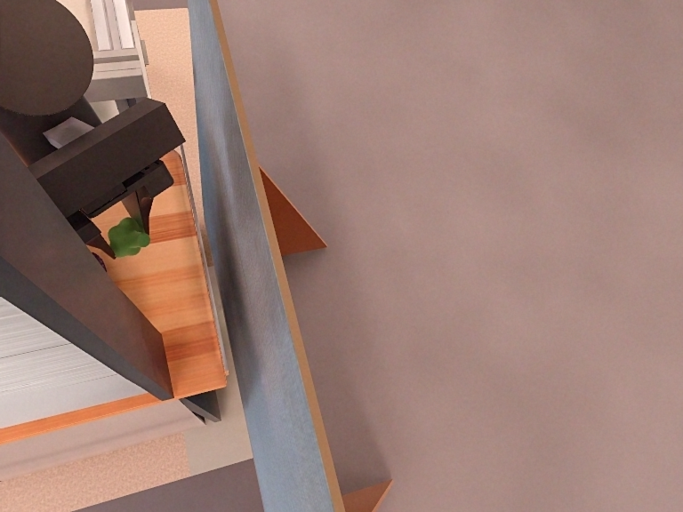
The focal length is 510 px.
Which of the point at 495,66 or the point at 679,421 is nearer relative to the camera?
the point at 679,421

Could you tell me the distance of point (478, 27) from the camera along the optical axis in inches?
56.40

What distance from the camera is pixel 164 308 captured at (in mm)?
486

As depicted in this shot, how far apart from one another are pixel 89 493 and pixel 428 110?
1.094 metres

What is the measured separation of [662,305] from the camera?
1.218 meters

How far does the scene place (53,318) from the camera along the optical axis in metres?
0.180

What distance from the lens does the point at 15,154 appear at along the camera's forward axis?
0.183 meters

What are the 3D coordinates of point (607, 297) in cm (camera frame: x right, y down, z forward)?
(62.6, 9.7, 119.6)

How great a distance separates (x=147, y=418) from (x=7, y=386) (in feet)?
0.914

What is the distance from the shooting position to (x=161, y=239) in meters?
0.510

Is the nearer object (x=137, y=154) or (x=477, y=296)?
(x=137, y=154)

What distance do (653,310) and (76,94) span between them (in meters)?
1.307

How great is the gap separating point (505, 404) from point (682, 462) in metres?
0.409

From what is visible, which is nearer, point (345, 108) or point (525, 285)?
point (525, 285)

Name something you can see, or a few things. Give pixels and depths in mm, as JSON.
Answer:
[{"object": "green vegetable", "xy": [123, 239], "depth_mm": 430}]

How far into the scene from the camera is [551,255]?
3.963 ft

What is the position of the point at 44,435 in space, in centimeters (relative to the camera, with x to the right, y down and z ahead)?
(-26.5, 16.0, 45.4)

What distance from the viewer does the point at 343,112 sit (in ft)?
4.068
